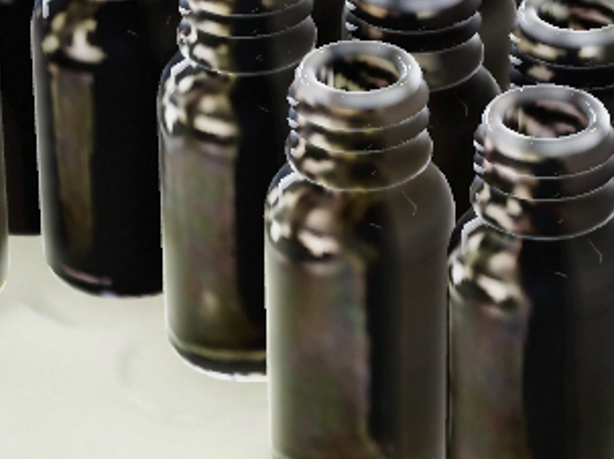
Question: Estimate how far the spot at pixel column 127, row 116 lies from the spot at pixel column 580, row 90 in the physical scene.
A: 69 millimeters
B: 141 millimeters
Answer: A: 69 millimeters

Question: How far into the scene is the spot at pixel column 600, row 128, counting from the camera?
A: 947 millimeters
B: 134 millimeters
C: 257 millimeters
D: 494 millimeters
Answer: D: 494 millimeters

Question: If I'm looking through this camera, how far away is the spot at pixel column 531, row 9?
A: 4414 millimeters
B: 519 millimeters
C: 2162 millimeters
D: 1059 millimeters
Answer: B: 519 millimeters

